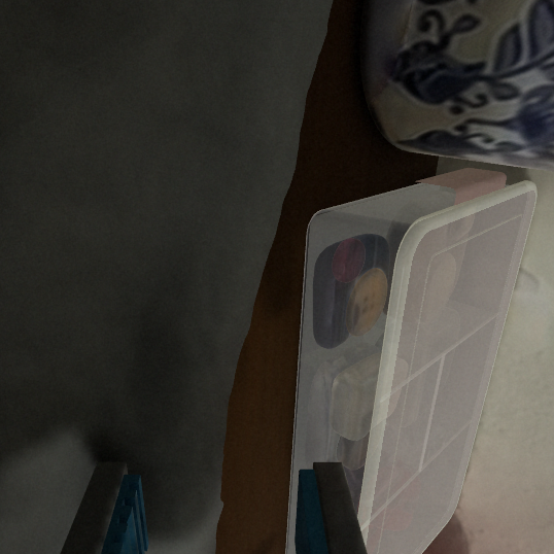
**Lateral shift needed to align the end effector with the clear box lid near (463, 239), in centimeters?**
Roughly 7.0 centimeters to the right.

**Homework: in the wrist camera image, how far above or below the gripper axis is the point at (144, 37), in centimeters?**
That's 8.8 centimeters up, gripper frame.

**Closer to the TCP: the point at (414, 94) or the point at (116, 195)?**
closer: the point at (116, 195)

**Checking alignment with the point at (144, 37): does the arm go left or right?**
Pretty sure it's left.

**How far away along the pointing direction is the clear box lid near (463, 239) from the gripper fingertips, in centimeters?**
6.7 centimeters forward.

